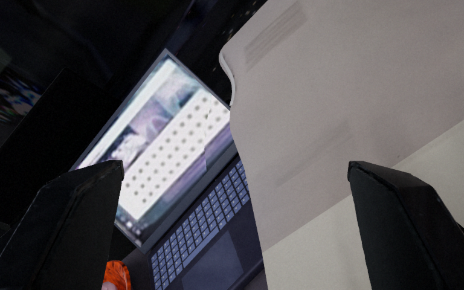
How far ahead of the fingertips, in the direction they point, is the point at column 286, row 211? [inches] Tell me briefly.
8.5 inches ahead.
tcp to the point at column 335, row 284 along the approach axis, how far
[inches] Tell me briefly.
5.0 inches or so.
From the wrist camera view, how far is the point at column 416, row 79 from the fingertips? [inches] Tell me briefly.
About 11.6 inches from the point at column 416, row 79.
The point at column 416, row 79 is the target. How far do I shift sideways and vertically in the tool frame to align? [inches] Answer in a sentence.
Shift 6.0 inches right and 2.7 inches down.
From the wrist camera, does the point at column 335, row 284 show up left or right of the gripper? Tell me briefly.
From what I can see, right.
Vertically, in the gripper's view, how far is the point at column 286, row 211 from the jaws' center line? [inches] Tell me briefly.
7.4 inches down relative to the gripper axis.
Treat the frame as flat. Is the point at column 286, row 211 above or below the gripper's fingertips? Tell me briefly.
In the frame, the point at column 286, row 211 is below the gripper's fingertips.
